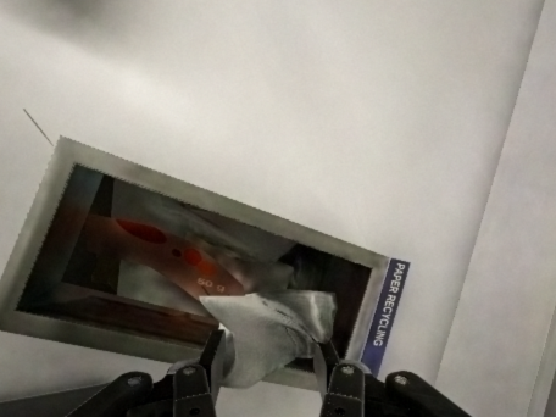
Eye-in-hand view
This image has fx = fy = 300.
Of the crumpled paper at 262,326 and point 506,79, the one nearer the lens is the crumpled paper at 262,326.
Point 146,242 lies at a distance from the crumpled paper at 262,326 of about 34.3 cm.
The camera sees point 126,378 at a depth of 10.7 cm.
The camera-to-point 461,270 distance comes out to 38.3 cm.
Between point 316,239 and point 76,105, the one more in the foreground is point 76,105.
